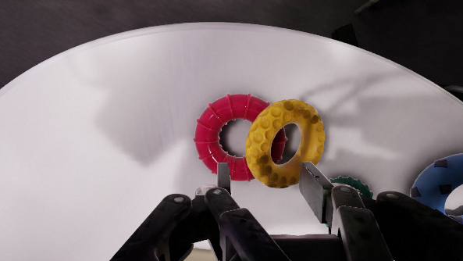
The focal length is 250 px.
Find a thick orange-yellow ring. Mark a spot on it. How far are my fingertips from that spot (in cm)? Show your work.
Where the fingertips would meet: at (262, 173), depth ~ 16.9 cm
Thick orange-yellow ring: at (281, 112), depth ~ 21.5 cm
Ahead = object depth - fingertip depth = 21.5 - 16.9 = 4.6 cm
Right of the fingertips ~ 2.6 cm
Down from the fingertips ~ -4.3 cm
Distance = sqrt(ahead**2 + right**2 + down**2) = sqrt(4.6**2 + 2.6**2 + (-4.3)**2) = 6.8 cm
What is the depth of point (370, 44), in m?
1.19
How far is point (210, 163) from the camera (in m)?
0.25
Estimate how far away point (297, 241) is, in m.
0.09
